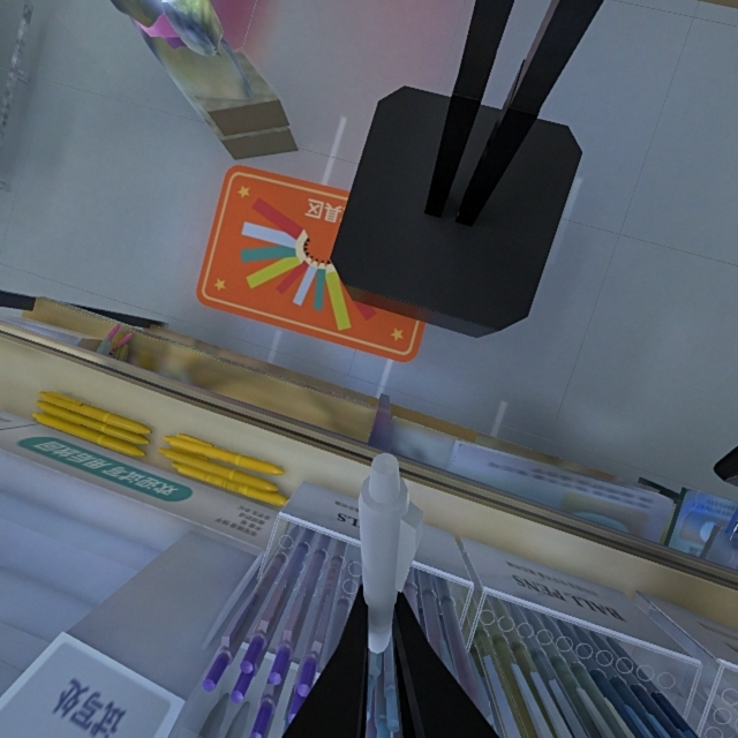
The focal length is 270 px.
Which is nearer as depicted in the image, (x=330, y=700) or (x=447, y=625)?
(x=330, y=700)

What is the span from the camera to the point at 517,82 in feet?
1.441

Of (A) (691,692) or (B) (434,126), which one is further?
(B) (434,126)

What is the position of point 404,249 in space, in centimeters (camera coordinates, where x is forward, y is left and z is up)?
(80.1, -10.4, 35.2)

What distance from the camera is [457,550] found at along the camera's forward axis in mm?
258

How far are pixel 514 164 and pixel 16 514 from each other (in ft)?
3.807

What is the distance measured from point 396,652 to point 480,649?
180 millimetres

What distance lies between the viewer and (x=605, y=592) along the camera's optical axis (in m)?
0.265

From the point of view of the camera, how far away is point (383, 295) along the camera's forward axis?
0.808m

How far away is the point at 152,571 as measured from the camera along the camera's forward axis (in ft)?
0.682

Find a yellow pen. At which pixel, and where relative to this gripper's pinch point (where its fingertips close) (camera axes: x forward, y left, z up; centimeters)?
(265, 466), offset (18.2, 11.5, -1.3)

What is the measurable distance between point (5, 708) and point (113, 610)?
46 millimetres

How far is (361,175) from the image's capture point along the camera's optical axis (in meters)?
0.808

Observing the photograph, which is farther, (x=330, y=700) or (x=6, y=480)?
(x=6, y=480)

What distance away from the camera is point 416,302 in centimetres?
80.0

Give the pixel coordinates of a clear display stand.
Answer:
[566,615]

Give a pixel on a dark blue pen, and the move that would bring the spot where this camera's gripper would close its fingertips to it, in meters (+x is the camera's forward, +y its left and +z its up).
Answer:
(682, 725), offset (0.084, -0.219, -0.163)

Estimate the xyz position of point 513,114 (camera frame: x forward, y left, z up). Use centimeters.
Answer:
(44.8, -23.9, 42.0)

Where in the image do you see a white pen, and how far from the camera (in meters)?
(397, 521), 0.061 meters

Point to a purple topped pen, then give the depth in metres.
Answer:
[315, 656], 0.150 metres

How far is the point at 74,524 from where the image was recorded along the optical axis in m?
0.259

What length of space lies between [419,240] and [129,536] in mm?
850
